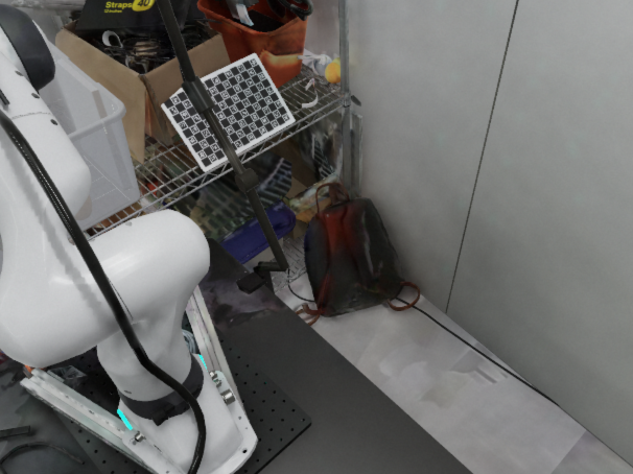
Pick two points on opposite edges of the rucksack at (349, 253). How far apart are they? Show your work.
Physical size ≈ 44.7 cm
Opposite edges: (338, 182), (359, 309)
Apparent size = √((359 - 338)² + (309 - 182)²) = 129 px
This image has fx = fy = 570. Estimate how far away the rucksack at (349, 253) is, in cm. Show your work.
Distance from the camera = focal length × physical size / apparent size = 570 × 44.7 / 129 = 197.5 cm
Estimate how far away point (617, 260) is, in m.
1.351
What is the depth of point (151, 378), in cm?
76.8
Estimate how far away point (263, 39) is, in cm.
149.4
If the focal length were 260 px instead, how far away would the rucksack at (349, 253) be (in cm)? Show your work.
Distance from the camera = focal length × physical size / apparent size = 260 × 44.7 / 129 = 90.1 cm
